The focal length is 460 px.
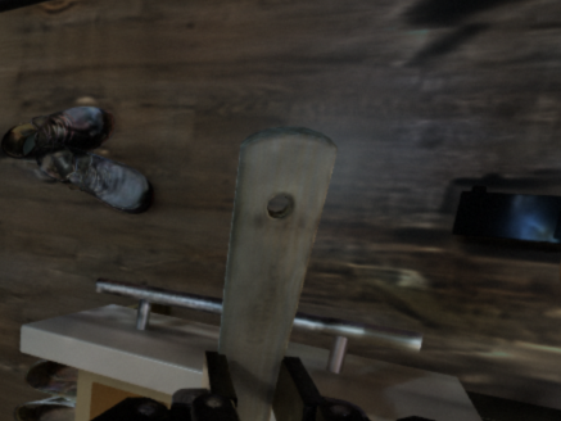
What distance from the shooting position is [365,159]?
1.043 metres

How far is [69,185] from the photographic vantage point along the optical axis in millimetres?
1104

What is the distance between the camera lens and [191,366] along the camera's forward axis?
0.227m

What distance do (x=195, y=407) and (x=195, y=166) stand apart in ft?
3.393

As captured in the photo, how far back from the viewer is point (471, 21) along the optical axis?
103.1 cm

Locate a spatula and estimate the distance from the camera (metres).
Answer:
(261, 306), 0.153 metres

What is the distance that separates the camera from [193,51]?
1140mm

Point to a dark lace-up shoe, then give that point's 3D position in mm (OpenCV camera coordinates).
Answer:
(21, 136), at (-706, -200, 1184)

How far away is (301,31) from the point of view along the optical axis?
1093 millimetres

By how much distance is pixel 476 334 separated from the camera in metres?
0.972

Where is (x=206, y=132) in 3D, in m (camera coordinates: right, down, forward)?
(-0.192, -0.164, 1.118)

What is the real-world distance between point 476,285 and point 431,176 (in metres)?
0.221

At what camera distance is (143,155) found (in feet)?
3.763

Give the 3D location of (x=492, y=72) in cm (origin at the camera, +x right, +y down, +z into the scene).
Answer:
(33.2, -21.2, 101.6)
